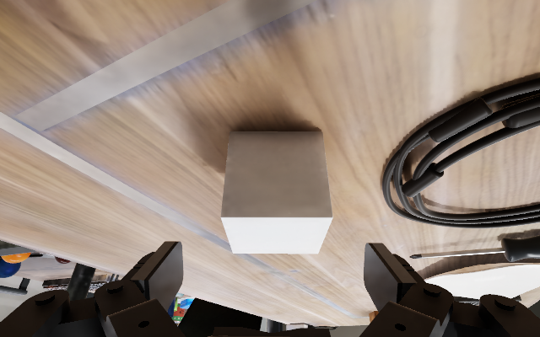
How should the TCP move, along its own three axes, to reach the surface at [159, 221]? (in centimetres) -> Move the gripper 12.8 cm left, 4.7 cm down and 18.2 cm forward.
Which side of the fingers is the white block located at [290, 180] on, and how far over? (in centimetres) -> About 1.0 cm right, I think.
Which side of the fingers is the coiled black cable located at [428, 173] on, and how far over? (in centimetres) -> About 11.1 cm right, I think.
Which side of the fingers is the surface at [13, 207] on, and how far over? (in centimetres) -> About 26.9 cm left, I think.
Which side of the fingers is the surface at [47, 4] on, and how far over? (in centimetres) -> About 10.2 cm left, I think.
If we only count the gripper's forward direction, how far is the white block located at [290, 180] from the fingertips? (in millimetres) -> 42 mm forward.
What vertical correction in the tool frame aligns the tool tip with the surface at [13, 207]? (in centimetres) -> In the gripper frame, the vertical correction needed to align with the surface at [13, 207] is 2.4 cm down.
